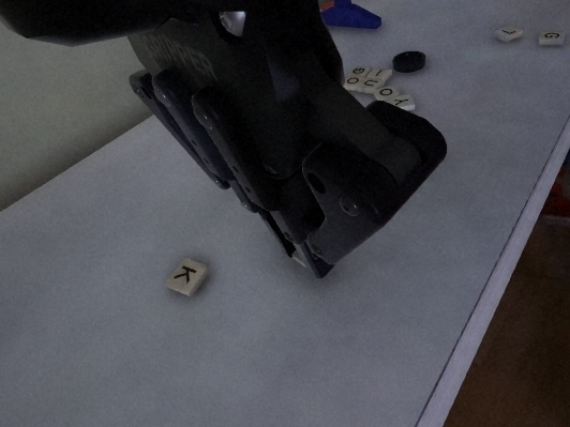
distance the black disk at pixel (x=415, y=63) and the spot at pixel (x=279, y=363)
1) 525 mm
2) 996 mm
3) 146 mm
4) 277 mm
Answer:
4)
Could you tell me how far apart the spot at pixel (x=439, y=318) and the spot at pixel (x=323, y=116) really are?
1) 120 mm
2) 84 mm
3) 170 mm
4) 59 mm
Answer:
1)
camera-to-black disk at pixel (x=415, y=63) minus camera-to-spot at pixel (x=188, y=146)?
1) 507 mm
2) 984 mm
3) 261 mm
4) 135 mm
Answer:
4)
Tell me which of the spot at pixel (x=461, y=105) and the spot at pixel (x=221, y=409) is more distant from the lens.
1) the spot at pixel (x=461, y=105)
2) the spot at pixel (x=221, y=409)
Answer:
1)
